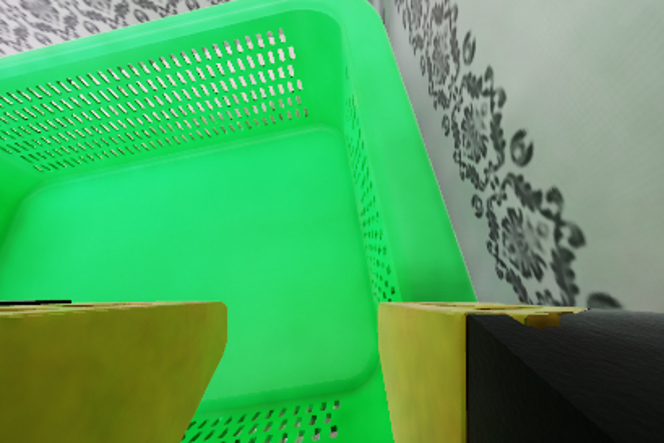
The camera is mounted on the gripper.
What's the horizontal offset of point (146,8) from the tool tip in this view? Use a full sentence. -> I need to move sideways to line up with point (146,8), and the move is 20.3 centimetres to the left.
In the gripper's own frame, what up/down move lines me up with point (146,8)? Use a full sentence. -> For the arm to point straight at point (146,8), its up/down shift in the end effector's frame is 23.9 centimetres up.
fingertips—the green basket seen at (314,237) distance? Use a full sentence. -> The distance separating the green basket from the fingertips is 11.6 centimetres.
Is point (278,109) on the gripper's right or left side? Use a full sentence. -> The lateral correction needed for point (278,109) is to the left.
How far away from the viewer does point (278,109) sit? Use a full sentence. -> Along the camera's viewing axis, point (278,109) is 22.6 centimetres out.
